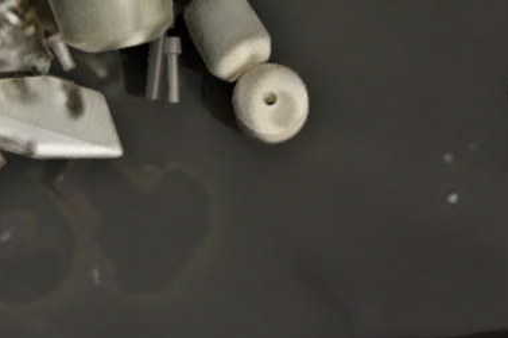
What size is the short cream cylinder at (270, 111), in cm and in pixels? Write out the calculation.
Real size ≈ 1.8 cm
Edge pixels: (270, 63), (270, 144)
Size in the image = 144 − 63 = 81 px
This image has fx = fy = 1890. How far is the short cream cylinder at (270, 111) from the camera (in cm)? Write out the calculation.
Distance = focal length × real size / size in the image = 1890 × 1.8 / 81 = 42.0 cm
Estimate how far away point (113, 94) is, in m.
0.446
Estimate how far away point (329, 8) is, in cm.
44.7
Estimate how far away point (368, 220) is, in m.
0.437
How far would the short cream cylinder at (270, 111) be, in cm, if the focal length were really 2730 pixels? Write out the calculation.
Distance = focal length × real size / size in the image = 2730 × 1.8 / 81 = 60.7 cm
